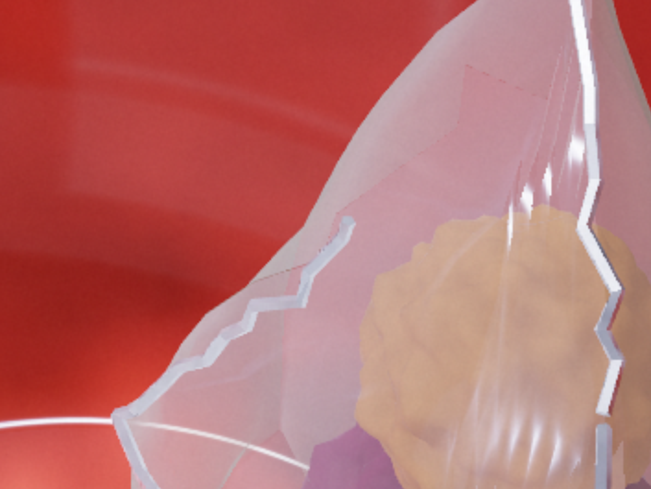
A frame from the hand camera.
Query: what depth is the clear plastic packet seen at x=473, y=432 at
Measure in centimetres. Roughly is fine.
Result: 10 cm
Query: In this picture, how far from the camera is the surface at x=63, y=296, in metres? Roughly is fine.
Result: 0.16 m
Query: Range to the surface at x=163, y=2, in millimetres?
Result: 151 mm
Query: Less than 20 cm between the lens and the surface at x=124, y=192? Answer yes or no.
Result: yes
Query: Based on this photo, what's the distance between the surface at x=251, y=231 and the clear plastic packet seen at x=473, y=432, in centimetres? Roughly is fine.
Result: 6 cm
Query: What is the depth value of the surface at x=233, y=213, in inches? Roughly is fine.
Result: 6 in
